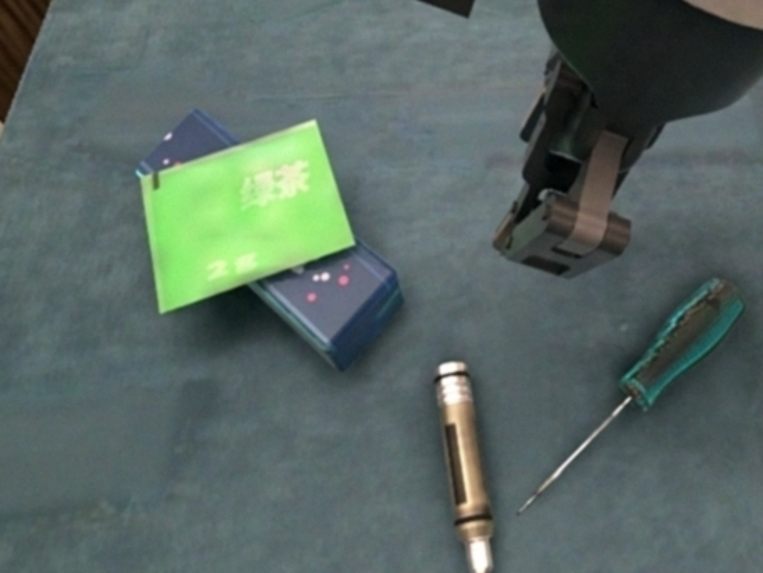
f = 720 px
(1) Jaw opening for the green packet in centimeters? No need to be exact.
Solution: 10 centimetres.
